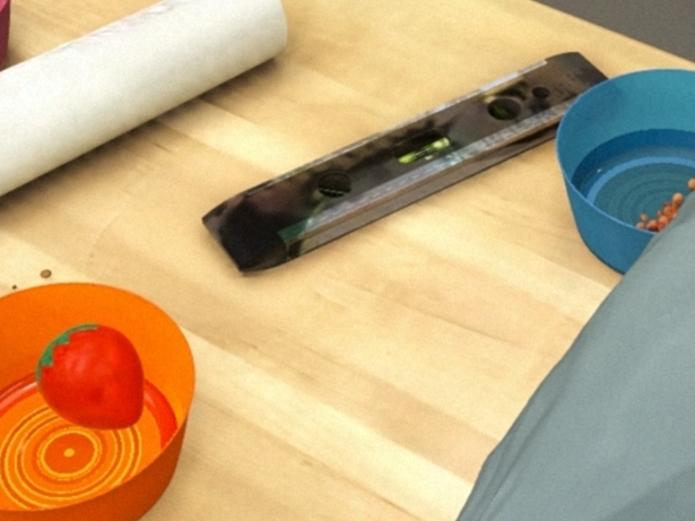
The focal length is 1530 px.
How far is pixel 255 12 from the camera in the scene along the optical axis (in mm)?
819

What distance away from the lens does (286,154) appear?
2.655ft

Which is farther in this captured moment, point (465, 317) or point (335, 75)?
point (335, 75)

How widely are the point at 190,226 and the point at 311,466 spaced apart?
16.1 centimetres

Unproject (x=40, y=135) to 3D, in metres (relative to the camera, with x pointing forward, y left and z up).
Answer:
(0.771, 0.153, 0.063)

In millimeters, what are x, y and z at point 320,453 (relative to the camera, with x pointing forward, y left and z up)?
(677, 12, -85)

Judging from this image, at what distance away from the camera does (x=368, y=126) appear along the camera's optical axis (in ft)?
2.696

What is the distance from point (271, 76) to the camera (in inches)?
33.58

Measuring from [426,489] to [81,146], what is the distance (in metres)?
0.264

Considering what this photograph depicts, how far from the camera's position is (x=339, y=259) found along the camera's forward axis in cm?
75.6

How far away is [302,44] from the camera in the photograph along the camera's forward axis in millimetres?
871

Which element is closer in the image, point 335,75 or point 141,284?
point 141,284

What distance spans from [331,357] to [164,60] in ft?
0.630

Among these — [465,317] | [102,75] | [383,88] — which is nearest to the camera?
[465,317]

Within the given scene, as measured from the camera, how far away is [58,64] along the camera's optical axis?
2.565ft

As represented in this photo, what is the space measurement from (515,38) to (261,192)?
0.635ft

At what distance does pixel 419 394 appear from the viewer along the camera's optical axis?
0.697m
